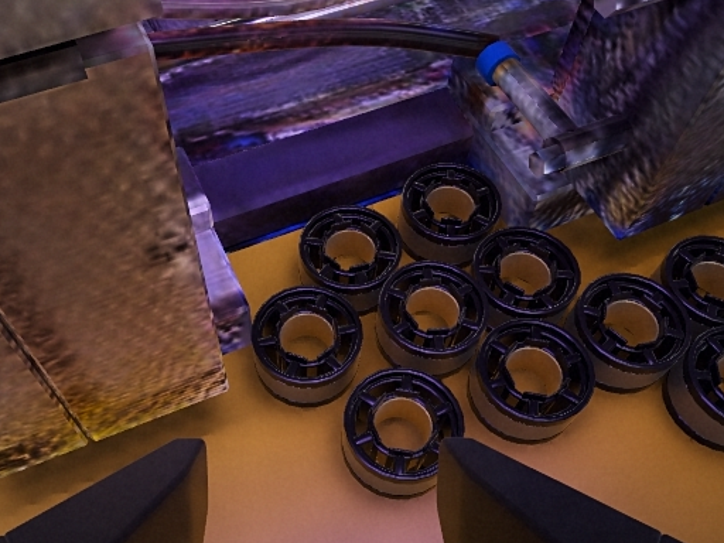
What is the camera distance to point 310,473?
0.514 ft

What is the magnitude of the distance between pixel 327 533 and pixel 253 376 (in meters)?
0.041

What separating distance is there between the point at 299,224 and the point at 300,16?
53mm

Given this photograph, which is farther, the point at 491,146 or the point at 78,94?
the point at 491,146

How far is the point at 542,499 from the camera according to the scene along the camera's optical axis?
0.229 feet

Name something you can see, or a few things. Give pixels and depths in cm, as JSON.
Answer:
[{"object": "bare stator", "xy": [692, 386], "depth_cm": 16.1}]

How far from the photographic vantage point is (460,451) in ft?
0.283

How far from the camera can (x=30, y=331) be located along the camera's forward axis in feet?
0.331

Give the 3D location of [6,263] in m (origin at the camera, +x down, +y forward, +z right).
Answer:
(-0.001, 0.088, -0.046)

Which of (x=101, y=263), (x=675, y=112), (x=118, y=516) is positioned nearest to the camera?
(x=118, y=516)

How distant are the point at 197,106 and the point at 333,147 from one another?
54mm

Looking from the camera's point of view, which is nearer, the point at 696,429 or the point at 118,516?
the point at 118,516

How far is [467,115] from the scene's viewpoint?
19.9 cm

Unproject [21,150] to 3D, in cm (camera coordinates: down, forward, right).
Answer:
(-1.3, 7.6, -3.8)

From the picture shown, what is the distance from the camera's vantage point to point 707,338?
16.9 cm

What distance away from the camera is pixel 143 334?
115mm

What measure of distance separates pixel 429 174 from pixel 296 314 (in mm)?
56

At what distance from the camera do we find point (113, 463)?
154mm
